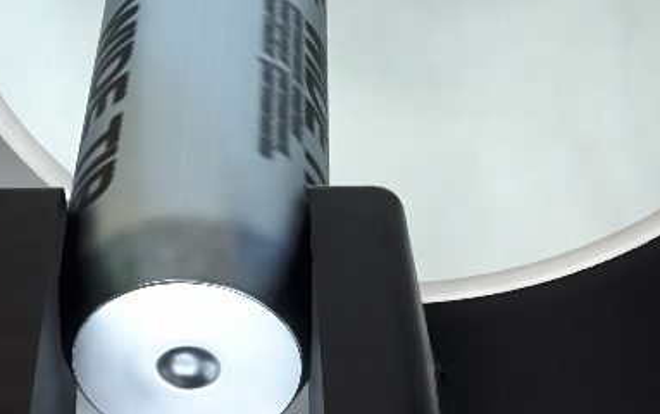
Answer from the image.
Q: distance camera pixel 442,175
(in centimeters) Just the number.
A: 17.9
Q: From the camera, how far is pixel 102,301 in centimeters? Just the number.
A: 10.6
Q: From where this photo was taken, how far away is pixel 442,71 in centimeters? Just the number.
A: 19.1
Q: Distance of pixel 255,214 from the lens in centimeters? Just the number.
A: 10.8
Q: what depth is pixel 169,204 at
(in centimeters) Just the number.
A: 10.7
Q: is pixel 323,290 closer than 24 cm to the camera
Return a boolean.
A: True
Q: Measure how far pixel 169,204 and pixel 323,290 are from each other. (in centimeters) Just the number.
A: 1.3
